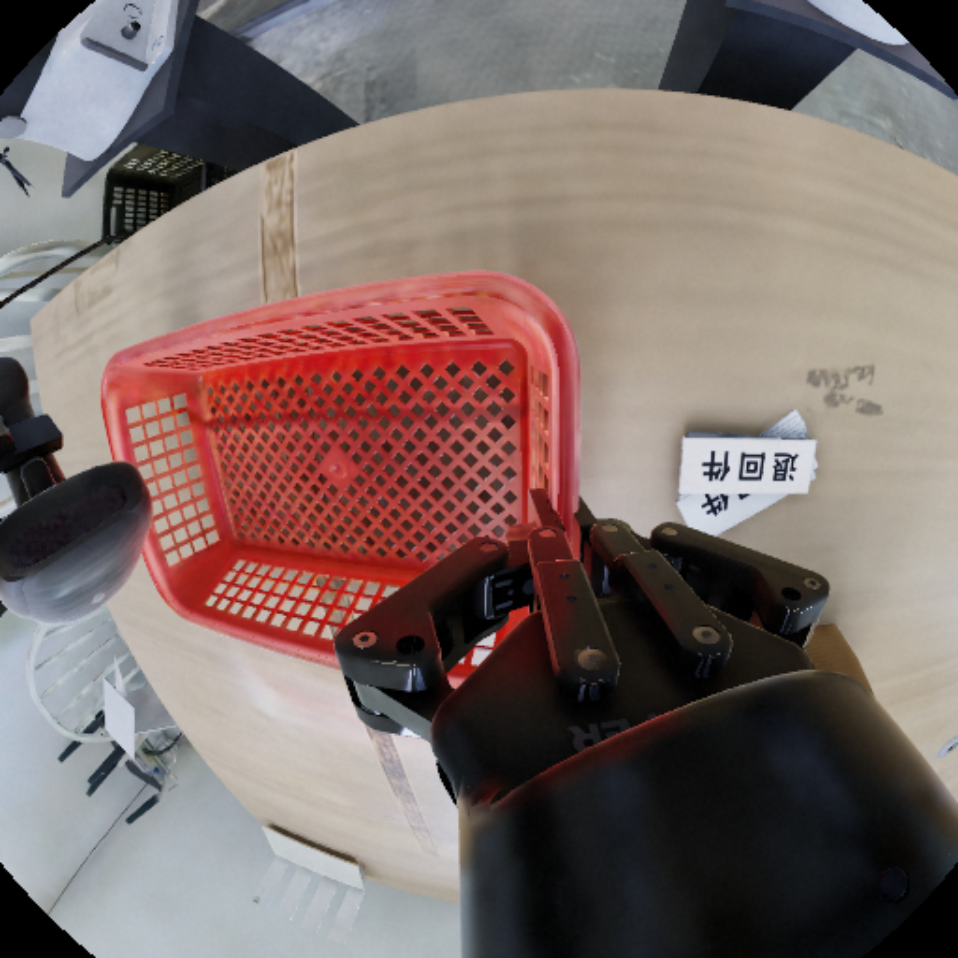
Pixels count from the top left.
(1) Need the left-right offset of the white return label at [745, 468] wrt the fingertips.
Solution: Right: 11 cm.
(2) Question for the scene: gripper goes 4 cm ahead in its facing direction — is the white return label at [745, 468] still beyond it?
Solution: Nope.
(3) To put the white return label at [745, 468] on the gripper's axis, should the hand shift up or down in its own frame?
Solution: Up.
